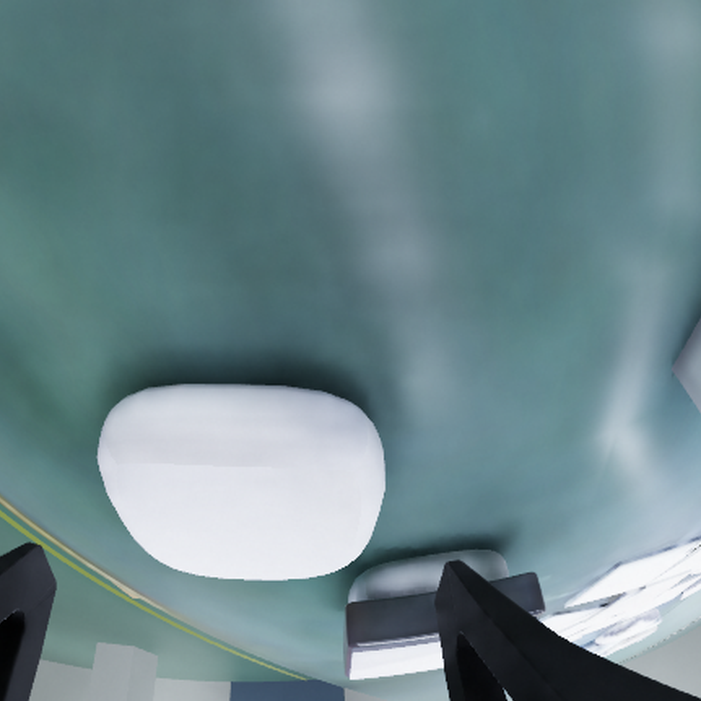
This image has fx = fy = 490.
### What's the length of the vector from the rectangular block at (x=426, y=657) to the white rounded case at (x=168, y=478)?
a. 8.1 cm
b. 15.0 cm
b.

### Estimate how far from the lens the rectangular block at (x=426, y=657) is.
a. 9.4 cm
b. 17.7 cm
b.

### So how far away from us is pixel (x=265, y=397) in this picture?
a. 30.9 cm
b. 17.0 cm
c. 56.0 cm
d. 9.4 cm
d.

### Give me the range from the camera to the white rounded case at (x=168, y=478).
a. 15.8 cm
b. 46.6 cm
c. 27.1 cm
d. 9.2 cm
d.

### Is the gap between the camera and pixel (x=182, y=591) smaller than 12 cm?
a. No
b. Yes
a.

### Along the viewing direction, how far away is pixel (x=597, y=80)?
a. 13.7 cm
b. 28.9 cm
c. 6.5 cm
c.

